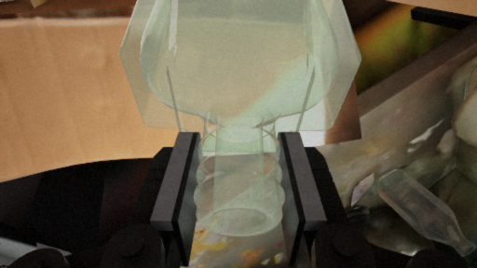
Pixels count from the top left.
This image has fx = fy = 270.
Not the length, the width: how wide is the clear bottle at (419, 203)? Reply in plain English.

I'd estimate 73 millimetres.

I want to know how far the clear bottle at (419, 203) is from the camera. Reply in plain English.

It's roughly 509 millimetres from the lens.

